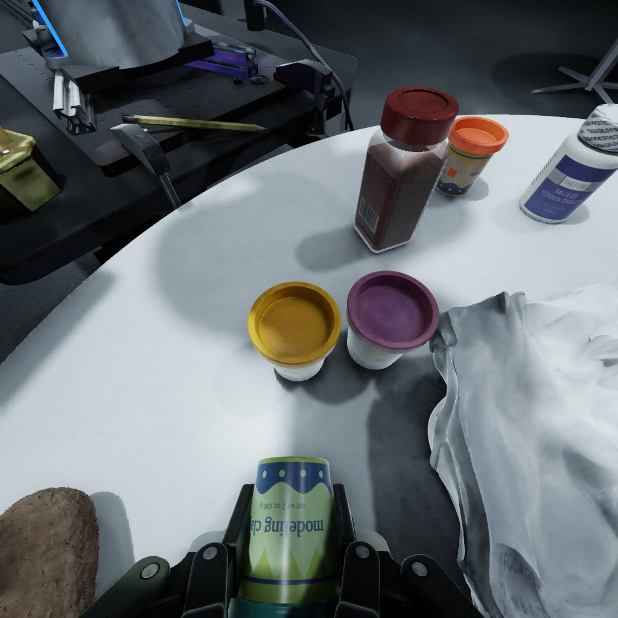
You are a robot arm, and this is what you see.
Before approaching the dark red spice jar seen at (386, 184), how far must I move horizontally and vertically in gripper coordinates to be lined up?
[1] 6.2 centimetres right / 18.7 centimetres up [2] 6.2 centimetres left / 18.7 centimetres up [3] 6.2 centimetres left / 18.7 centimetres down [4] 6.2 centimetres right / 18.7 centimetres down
1
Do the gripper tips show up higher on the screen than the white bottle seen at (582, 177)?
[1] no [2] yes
1
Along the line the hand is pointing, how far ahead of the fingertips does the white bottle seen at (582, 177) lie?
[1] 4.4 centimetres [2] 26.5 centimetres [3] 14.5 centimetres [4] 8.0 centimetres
4
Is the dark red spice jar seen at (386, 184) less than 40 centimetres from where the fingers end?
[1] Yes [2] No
1
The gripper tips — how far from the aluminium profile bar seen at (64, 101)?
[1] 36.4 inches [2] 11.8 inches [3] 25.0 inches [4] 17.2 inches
4
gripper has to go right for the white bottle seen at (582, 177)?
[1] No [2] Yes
2
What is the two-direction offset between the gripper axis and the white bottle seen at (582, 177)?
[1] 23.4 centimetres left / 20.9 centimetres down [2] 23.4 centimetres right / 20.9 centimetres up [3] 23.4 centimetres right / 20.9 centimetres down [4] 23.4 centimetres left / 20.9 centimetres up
2
